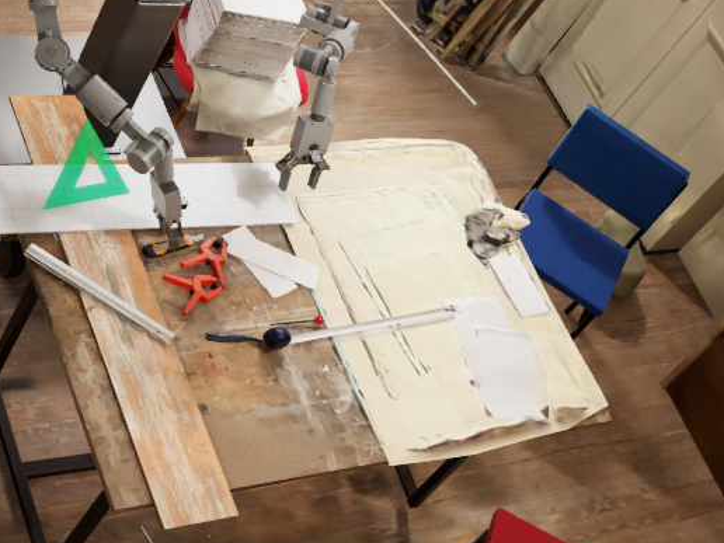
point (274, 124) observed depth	15.1 feet.
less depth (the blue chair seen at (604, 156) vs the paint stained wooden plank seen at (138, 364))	The paint stained wooden plank.
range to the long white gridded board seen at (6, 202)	11.8 feet.
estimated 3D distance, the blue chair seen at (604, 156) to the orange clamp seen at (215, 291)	5.3 feet.
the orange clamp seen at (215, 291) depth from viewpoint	12.2 feet.
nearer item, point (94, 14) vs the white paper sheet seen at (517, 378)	The white paper sheet seen at (517, 378).
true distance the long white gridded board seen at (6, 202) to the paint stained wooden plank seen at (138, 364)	1.7 feet.
